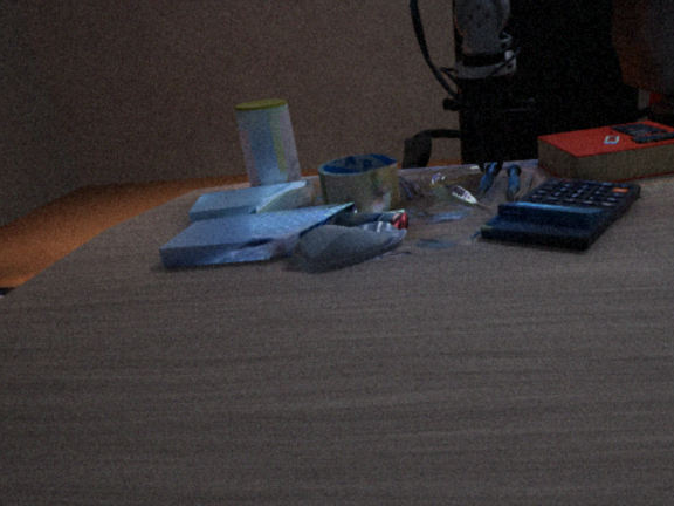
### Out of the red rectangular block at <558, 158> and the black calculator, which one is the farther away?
The red rectangular block

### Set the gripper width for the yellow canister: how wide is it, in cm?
6.4 centimeters

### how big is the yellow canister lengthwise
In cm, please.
10.6 centimeters

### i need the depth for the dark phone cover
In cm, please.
70.3 centimeters

